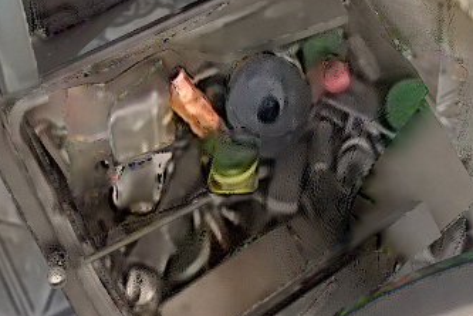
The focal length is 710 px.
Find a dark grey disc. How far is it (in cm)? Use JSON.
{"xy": [266, 88], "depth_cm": 59.7}
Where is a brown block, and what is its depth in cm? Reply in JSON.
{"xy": [185, 311], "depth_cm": 49.9}
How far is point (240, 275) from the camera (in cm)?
51.6
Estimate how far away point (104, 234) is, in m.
0.545
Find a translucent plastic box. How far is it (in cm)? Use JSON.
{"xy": [148, 103], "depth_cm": 57.2}
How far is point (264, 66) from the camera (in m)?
0.609
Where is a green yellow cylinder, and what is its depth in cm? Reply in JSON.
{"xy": [243, 171], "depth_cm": 54.8}
